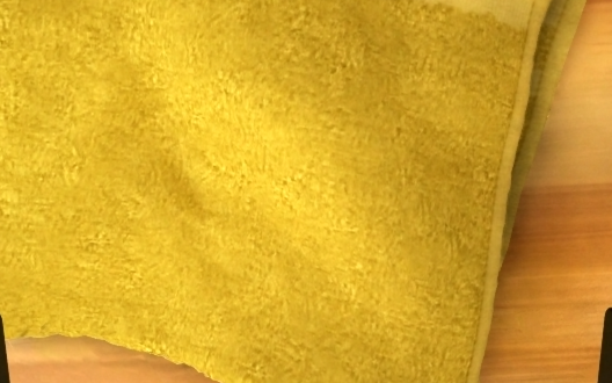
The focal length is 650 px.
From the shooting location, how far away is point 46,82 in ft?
0.69

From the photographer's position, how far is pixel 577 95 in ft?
0.71

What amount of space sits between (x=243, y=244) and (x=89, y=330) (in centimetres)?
6.5

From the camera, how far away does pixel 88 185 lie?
0.22 m

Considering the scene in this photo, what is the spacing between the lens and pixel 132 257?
0.737ft

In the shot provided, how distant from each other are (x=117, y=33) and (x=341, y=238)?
9.5cm

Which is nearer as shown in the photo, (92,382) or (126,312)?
(126,312)

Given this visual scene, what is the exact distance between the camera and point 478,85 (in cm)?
19.6

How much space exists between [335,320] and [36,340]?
0.12 metres

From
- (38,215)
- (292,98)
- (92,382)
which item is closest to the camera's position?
(292,98)

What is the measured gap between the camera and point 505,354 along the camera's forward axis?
0.24 meters

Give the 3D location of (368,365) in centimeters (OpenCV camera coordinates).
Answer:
(1.9, 5.3, 20.4)

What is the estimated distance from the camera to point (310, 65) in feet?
0.63

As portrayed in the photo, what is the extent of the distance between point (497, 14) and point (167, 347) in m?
0.15

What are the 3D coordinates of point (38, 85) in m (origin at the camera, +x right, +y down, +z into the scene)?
(-0.085, -0.034, 0.210)

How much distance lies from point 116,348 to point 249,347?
0.215ft

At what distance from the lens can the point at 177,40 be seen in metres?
0.20

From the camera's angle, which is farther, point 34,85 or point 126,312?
point 126,312

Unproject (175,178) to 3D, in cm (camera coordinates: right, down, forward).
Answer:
(-4.3, -0.5, 21.9)

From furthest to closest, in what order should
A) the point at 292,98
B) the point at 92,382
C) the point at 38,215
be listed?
the point at 92,382 > the point at 38,215 > the point at 292,98

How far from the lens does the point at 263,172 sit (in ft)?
0.67

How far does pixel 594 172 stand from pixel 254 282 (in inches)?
4.79
